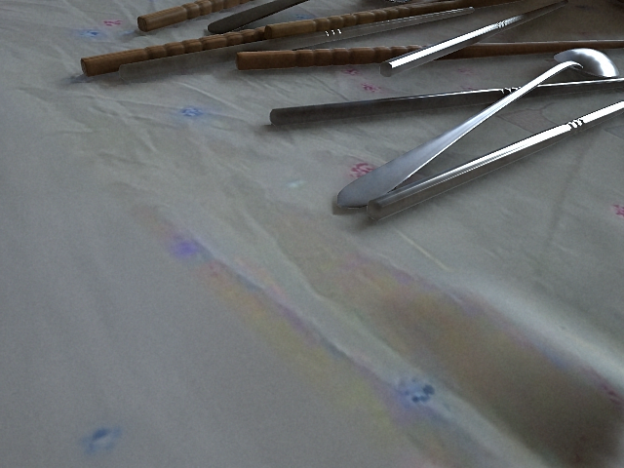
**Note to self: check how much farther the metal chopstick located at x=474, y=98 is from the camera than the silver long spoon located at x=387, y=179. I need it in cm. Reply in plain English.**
My estimate is 5 centimeters.

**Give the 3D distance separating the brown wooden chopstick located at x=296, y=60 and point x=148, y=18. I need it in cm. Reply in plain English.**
About 8 centimeters.

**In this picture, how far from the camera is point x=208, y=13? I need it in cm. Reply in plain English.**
It's roughly 30 centimeters from the lens.

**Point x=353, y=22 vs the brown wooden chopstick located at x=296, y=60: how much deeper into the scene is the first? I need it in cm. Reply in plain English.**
4 centimeters farther.

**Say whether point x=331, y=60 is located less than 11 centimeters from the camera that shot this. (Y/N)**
N

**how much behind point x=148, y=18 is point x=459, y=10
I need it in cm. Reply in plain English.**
6 centimeters farther.

